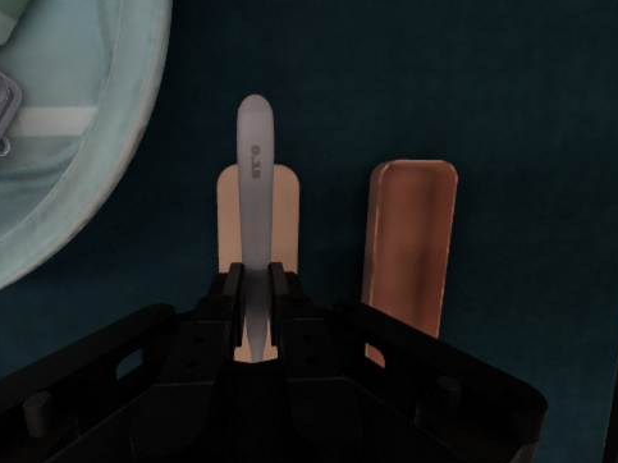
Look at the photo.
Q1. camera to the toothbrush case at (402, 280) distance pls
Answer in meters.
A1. 0.224 m.

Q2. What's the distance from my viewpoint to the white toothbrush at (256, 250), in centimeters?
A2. I'd estimate 14.4 cm.

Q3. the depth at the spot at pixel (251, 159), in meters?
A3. 0.134 m or so.

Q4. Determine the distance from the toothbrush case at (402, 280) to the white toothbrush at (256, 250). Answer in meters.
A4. My estimate is 0.120 m.

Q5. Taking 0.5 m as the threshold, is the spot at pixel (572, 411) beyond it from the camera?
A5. No.

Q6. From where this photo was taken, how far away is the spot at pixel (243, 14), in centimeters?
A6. The camera is 17.9 cm from the spot at pixel (243, 14).

